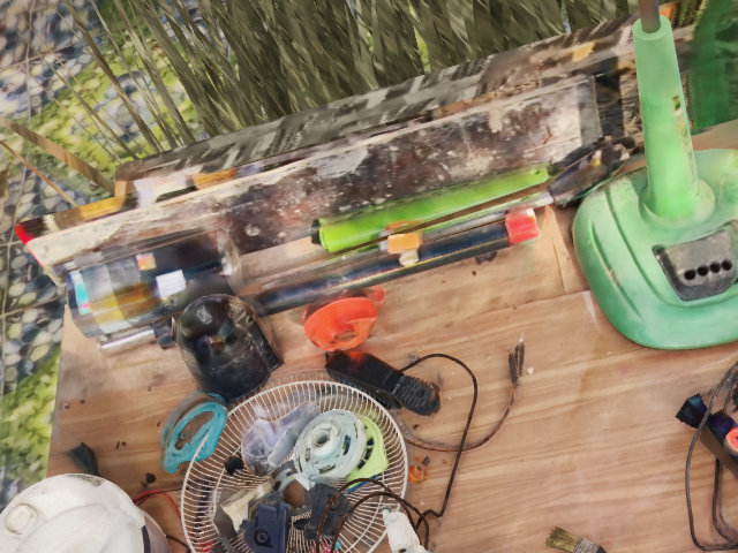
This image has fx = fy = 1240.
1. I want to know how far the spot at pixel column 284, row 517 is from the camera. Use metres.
1.73 m.
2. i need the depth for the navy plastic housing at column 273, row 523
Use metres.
1.72 m.
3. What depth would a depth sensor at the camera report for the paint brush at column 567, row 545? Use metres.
1.62 m.
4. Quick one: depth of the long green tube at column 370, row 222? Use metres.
2.01 m.
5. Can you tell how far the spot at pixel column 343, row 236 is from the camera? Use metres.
2.01 m.
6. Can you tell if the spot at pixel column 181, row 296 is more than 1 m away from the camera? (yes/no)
Yes.
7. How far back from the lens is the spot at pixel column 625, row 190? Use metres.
1.89 m.
